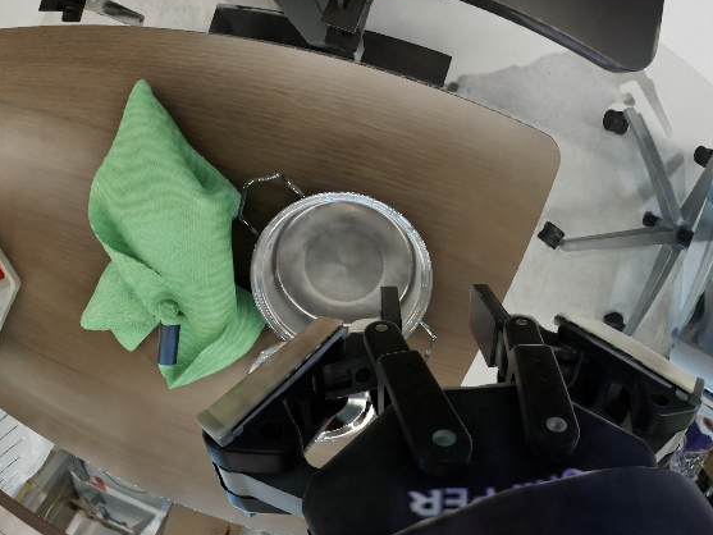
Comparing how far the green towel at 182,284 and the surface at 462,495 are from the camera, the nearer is the surface at 462,495.
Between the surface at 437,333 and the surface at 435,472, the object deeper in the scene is the surface at 437,333.
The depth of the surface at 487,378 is 107.6 cm.
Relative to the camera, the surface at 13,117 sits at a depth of 19.8 cm.
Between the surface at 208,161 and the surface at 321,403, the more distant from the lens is the surface at 208,161.
